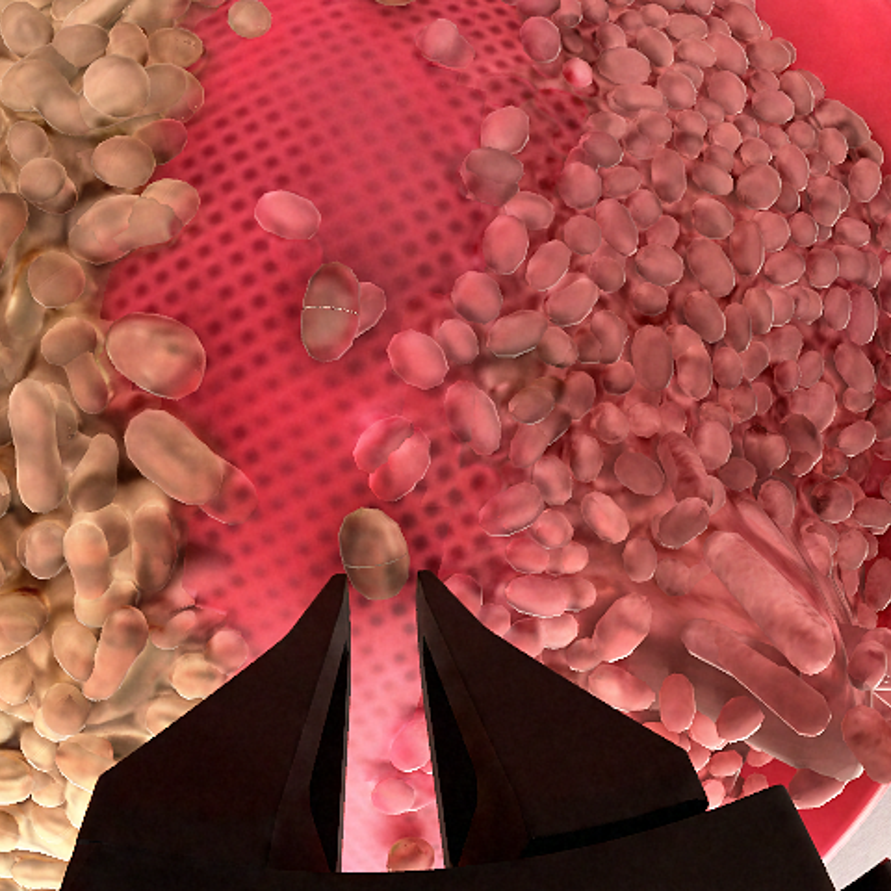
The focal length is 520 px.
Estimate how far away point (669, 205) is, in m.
0.104
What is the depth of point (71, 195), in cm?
9.1
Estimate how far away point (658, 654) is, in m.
0.093
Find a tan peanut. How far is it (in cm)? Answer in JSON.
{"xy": [366, 541], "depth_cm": 10.0}
